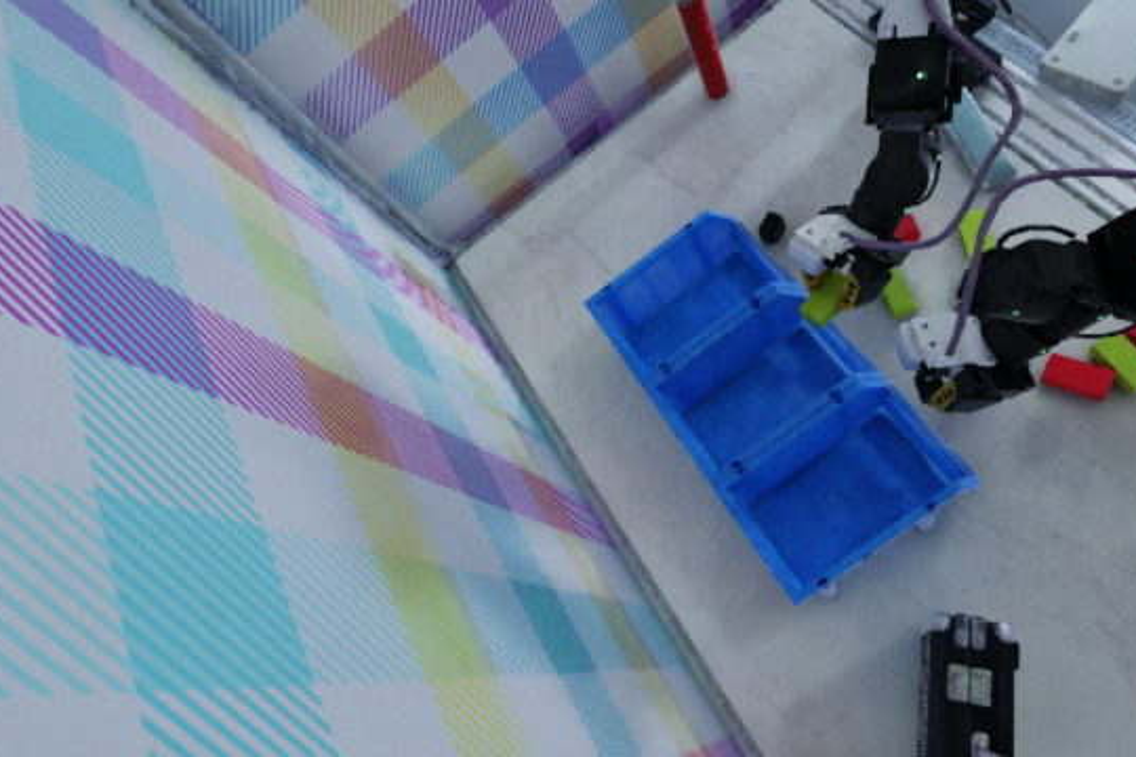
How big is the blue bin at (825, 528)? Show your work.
True span ≈ 23.4 cm
Edge pixels: (757, 552), (931, 427)
Span in the image = √((931 - 757)² + (552 - 427)²) = 214 px
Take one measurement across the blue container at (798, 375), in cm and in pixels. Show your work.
True span ≈ 23.7 cm
Edge pixels: (677, 437), (837, 327)
Span in the image = √((837 - 677)² + (437 - 327)²) = 194 px
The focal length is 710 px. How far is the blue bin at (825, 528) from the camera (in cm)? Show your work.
Distance = focal length × true span / span in the image = 710 × 23.4 / 214 = 77.6 cm
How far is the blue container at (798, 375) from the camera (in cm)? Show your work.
Distance = focal length × true span / span in the image = 710 × 23.7 / 194 = 86.7 cm
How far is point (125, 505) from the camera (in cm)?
29.2
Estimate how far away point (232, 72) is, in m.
0.839
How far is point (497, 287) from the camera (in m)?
1.138
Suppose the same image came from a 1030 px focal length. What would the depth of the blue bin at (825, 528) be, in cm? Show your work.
Distance = focal length × true span / span in the image = 1030 × 23.4 / 214 = 112.6 cm
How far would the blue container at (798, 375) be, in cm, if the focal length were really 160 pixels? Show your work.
Distance = focal length × true span / span in the image = 160 × 23.7 / 194 = 19.5 cm
